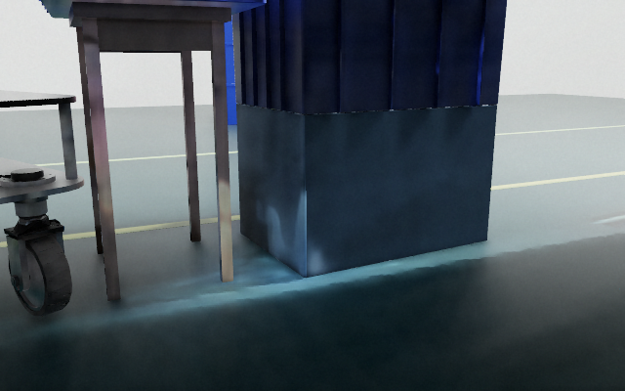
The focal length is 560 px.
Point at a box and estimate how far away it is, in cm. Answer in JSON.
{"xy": [372, 181], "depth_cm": 124.8}
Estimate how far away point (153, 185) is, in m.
2.133
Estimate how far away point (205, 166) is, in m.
2.508
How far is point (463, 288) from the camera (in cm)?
116.0
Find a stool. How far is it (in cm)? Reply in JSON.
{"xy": [104, 25], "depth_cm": 99.7}
